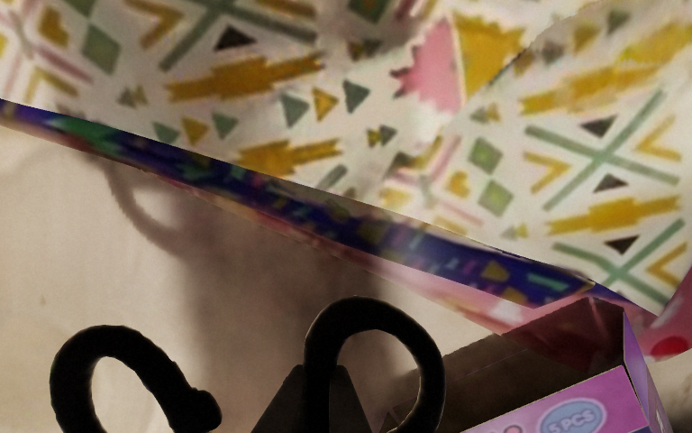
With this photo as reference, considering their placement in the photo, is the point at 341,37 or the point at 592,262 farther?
the point at 592,262

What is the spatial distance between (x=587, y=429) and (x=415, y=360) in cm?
10.8

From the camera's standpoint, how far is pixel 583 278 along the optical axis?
0.19 metres

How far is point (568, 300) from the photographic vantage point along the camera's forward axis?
0.19 metres

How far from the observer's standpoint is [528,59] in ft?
0.51

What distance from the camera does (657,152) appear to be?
167 millimetres

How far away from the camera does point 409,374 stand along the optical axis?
8.05 inches

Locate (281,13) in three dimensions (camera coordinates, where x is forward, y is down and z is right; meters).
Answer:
(0.149, -0.060, -0.019)

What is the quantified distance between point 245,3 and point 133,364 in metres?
0.10

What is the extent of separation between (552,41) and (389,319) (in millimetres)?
104

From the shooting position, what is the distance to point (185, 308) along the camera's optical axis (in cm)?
19.2

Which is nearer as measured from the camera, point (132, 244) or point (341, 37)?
point (341, 37)

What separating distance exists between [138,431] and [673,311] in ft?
0.73

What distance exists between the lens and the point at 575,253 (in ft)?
0.59

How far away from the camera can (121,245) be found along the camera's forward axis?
183 mm

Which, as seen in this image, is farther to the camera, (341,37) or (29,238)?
(29,238)

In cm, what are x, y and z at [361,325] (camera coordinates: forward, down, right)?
(10.6, 2.3, 0.3)
